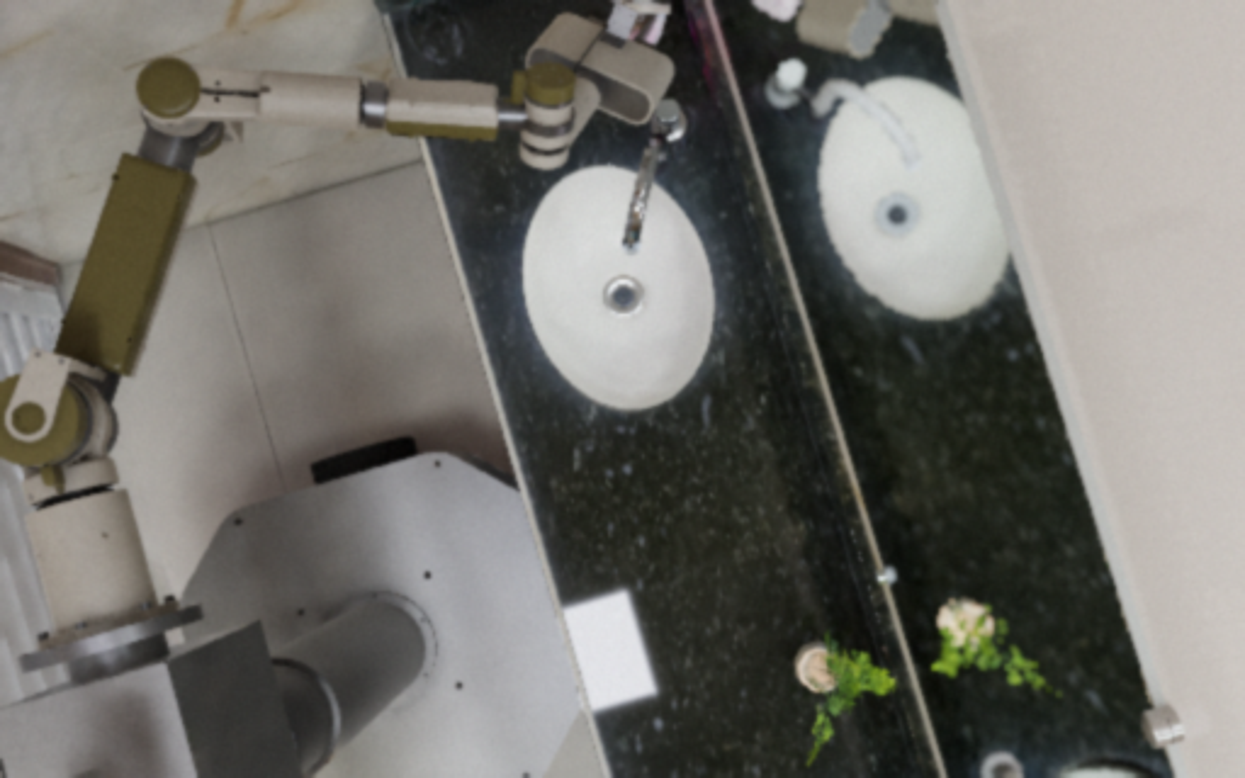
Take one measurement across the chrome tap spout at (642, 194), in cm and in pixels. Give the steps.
Actual span ~ 14.8 cm
Edges: (627, 254), (659, 133)
Span in the image = sqrt((659 - 627)**2 + (254 - 133)**2) = 125 px
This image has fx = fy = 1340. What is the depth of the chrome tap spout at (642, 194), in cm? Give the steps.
Depth = focal length * actual span / span in the image = 1340 * 14.8 / 125 = 158.7 cm
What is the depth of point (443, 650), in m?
2.20
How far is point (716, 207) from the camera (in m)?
1.77
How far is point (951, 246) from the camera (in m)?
0.83
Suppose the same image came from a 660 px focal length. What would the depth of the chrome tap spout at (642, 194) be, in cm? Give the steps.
Depth = focal length * actual span / span in the image = 660 * 14.8 / 125 = 78.1 cm
